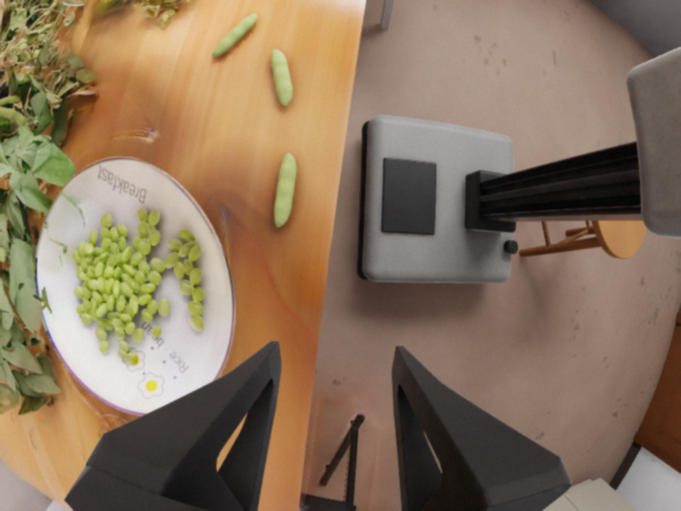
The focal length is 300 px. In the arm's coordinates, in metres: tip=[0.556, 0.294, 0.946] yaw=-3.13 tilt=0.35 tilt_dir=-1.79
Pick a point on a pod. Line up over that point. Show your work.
Pod: pixel (283, 92)
Going straight down, the gripper lands at: (322, 245)
Error right in the picture ≈ -0.040 m
Error up in the picture ≈ 0.152 m
Picture right, in the arm's axes = (cos(yaw), sin(yaw)) = (cos(-3.13), sin(-3.13)) = (-1.000, -0.012)
Picture up, in the arm's axes = (-sin(yaw), cos(yaw)) = (0.012, -1.000)
Move = error right × picture right + error up × picture up = -0.040 × (-1.000, -0.012) + 0.152 × (0.012, -1.000) = (0.042, -0.152) m
Goal = tip + move = (0.556, 0.294) + (0.042, -0.152) = (0.598, 0.142) m
Length of the move = √(0.042² + (-0.152)²) = 0.158 m
Lined up to begin with (within 0.02 m)? 0.158 ≥ 0.02, so no
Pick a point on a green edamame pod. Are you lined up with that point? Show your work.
Green edamame pod: pixel (286, 165)
Going straight down, the gripper lands at: (322, 245)
Error right in the picture ≈ -0.033 m
Error up in the picture ≈ 0.094 m
Picture right, in the arm's axes = (cos(yaw), sin(yaw)) = (cos(-3.13), sin(-3.13)) = (-1.000, -0.012)
Picture up, in the arm's axes = (-sin(yaw), cos(yaw)) = (0.012, -1.000)
Move = error right × picture right + error up × picture up = -0.033 × (-1.000, -0.012) + 0.094 × (0.012, -1.000) = (0.034, -0.094) m
Goal = tip + move = (0.556, 0.294) + (0.034, -0.094) = (0.590, 0.200) m
Length of the move = √(0.034² + (-0.094)²) = 0.100 m
Lined up (within 0.02 m)? 0.100 ≥ 0.02, so no
